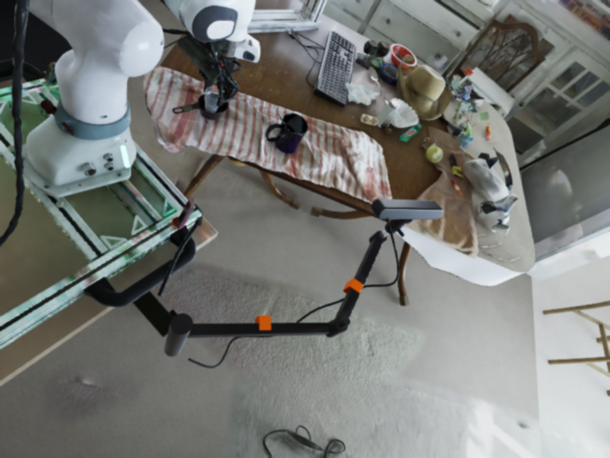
- nearer of the hat at [417, 95] and the spot at pixel [98, 239]: The spot at pixel [98, 239]
- nearer of the dark mug at [295, 126] and the black keyboard at [336, 57]: The dark mug
- nearer of the spot at pixel [196, 382] and the spot at pixel [176, 105]: The spot at pixel [176, 105]
- nearer of the spot at pixel [35, 23] and the spot at pixel [144, 334]: The spot at pixel [144, 334]
- nearer of the spot at pixel [423, 132] and the spot at pixel [399, 244]: The spot at pixel [423, 132]
